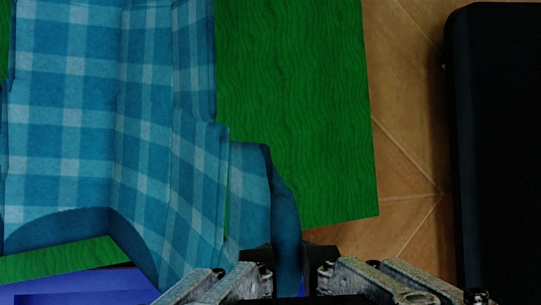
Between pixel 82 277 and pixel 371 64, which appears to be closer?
pixel 82 277

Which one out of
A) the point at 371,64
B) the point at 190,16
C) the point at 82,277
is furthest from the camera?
the point at 371,64

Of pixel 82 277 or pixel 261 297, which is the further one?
pixel 82 277

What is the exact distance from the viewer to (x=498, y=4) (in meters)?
0.666

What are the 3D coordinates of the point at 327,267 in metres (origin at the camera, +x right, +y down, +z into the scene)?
(0.018, 0.036, 0.165)

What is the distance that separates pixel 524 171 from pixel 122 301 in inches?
20.92

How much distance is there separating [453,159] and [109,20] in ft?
1.506

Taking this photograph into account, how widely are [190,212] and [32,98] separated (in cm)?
17.4

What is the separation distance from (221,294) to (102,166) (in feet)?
1.057

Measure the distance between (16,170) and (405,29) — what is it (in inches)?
20.76

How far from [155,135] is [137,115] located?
0.099 ft

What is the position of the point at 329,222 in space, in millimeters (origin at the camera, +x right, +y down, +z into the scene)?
(66, 78, 591)

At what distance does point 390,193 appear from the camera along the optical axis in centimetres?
72.3

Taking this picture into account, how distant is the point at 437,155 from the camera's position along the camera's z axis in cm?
74.7

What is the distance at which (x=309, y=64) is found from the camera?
0.577 meters

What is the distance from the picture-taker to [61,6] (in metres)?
0.412

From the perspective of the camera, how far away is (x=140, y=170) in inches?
15.69

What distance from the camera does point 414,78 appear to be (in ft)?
2.393

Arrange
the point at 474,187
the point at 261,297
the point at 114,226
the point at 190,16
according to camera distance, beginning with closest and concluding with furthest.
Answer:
the point at 261,297, the point at 190,16, the point at 114,226, the point at 474,187

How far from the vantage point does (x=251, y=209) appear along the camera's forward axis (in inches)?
10.40

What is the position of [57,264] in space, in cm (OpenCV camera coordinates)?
(-20.2, 10.6, 49.6)

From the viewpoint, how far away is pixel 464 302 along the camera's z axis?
120 millimetres

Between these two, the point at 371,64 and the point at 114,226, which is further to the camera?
the point at 371,64
